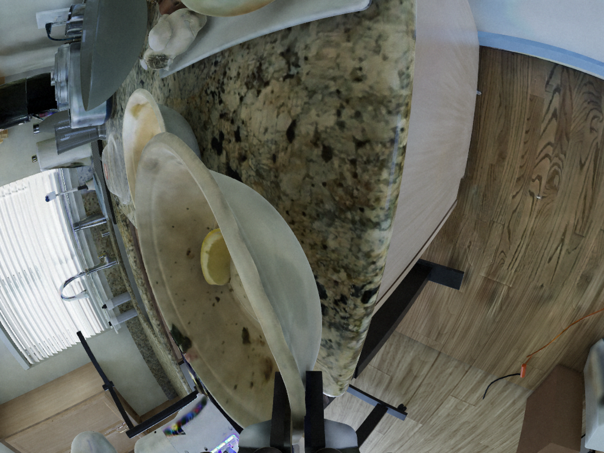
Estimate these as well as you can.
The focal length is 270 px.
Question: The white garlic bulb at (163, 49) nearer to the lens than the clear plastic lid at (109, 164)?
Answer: yes

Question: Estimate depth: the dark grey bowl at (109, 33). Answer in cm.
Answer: It's about 22.3 cm away.

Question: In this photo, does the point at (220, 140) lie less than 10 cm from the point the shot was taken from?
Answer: no

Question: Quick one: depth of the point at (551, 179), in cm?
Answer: That's 64.2 cm.

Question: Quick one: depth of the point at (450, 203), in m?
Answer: That's 0.729 m.

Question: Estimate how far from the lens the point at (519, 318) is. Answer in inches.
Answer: About 32.8 in from the camera.

